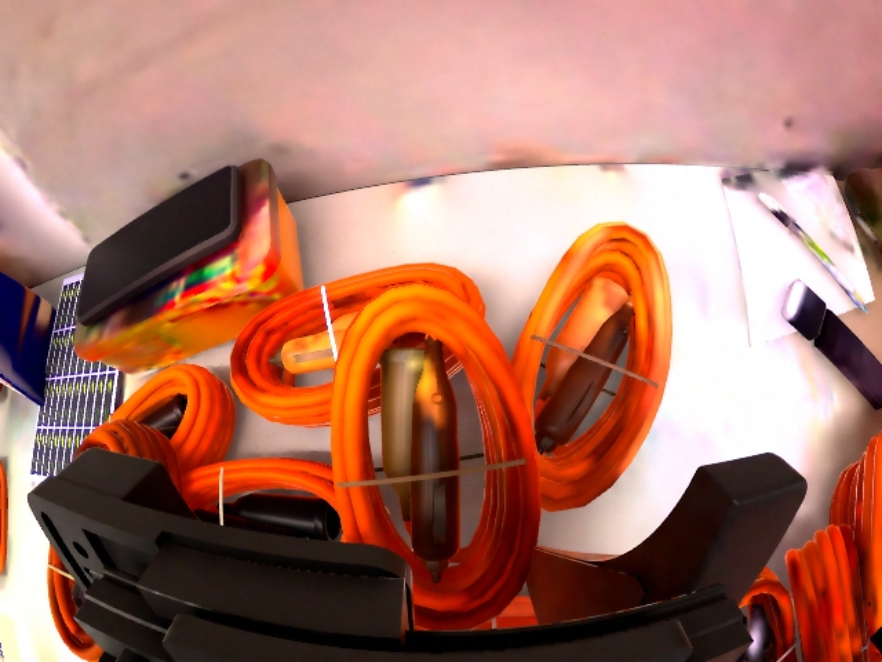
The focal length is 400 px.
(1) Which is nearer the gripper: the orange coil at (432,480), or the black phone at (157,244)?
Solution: The orange coil.
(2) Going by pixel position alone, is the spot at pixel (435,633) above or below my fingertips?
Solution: Below.
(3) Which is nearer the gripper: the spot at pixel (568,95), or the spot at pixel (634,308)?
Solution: The spot at pixel (634,308).
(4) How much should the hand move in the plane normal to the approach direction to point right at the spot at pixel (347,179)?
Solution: Left: 67 mm, up: 156 mm.
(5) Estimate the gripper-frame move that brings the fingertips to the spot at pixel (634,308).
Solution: Right: 108 mm, up: 82 mm, forward: 80 mm.
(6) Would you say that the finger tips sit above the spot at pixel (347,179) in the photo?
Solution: No.
